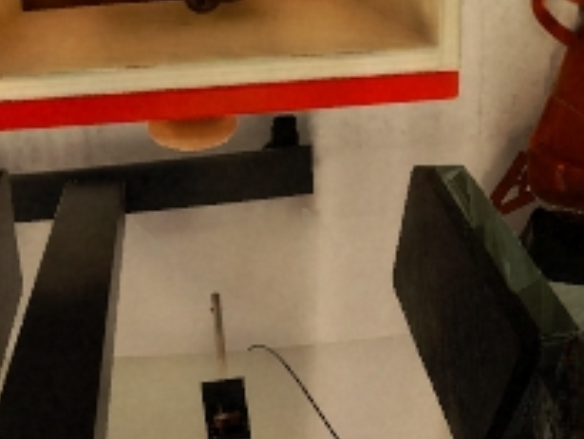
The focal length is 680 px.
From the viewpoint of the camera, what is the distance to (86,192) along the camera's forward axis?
0.860m

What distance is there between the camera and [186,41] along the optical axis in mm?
146

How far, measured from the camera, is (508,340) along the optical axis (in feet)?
0.217

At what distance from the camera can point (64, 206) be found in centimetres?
82.1

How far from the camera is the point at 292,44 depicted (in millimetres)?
141

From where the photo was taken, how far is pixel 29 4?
0.194m

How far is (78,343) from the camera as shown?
562mm

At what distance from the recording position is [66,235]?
74.9cm
